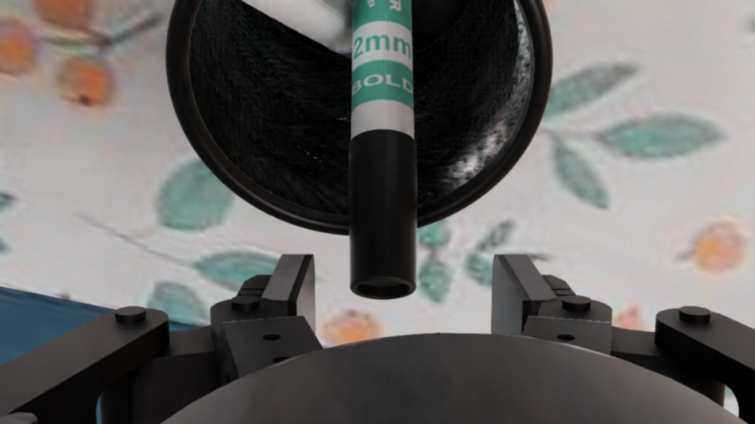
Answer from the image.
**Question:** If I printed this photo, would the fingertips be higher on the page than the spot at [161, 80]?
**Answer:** No.

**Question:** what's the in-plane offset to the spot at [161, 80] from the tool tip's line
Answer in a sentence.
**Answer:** You'd go 0.082 metres to the left and 0.040 metres up.

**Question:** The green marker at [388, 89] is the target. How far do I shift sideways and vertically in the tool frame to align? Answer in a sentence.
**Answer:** Aligning the claw with the green marker at [388, 89] in the gripper frame takes 0.003 metres to the left and 0.043 metres up.

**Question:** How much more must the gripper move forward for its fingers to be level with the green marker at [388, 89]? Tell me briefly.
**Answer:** Around 0.046 metres forward.

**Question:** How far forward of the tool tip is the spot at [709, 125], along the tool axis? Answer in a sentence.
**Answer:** That'd be 0.145 metres.

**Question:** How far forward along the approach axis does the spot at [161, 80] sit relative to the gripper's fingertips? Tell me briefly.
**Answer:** Still 0.138 metres.

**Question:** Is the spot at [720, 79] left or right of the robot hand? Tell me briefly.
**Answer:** Right, that's it.

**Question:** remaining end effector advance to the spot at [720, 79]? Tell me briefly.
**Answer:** 0.138 metres in the pointing direction.

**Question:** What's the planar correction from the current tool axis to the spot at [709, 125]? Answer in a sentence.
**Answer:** To center the spot at [709, 125] on the tool axis, the gripper moves 0.116 metres to the right and 0.023 metres up.

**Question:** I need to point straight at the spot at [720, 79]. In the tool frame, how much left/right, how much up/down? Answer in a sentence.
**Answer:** In the end effector's frame, pointing the fingers straight at the spot at [720, 79] calls for a shift of 0.116 metres to the right and 0.040 metres up.

